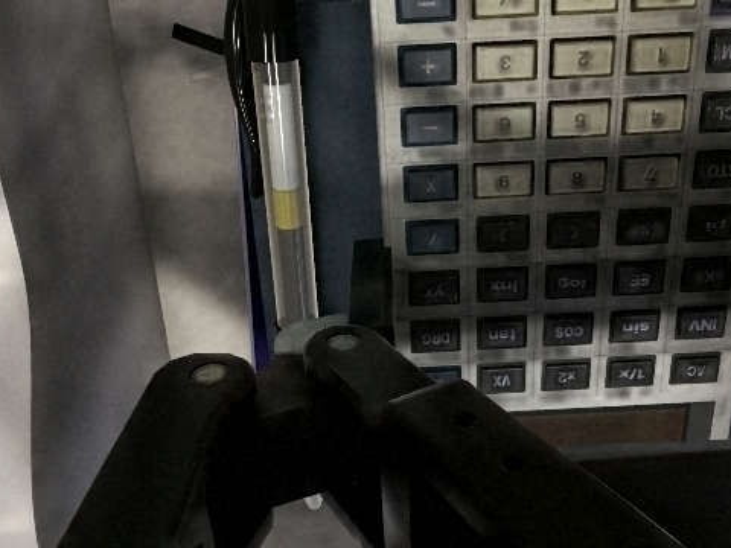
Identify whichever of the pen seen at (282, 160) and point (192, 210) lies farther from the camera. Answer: point (192, 210)
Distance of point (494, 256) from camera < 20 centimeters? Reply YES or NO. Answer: YES
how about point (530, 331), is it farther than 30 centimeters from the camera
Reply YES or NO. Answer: NO
